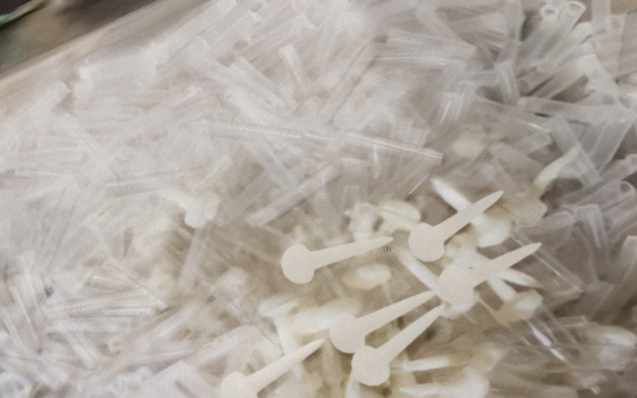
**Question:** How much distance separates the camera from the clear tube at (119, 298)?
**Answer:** about 802 millimetres

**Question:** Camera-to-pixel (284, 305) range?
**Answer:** about 792 millimetres

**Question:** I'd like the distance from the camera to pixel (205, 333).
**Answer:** about 795 millimetres

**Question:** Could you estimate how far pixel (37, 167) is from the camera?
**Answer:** about 842 millimetres

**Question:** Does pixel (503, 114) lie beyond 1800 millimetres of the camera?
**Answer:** nope

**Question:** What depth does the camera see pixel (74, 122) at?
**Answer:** about 852 millimetres

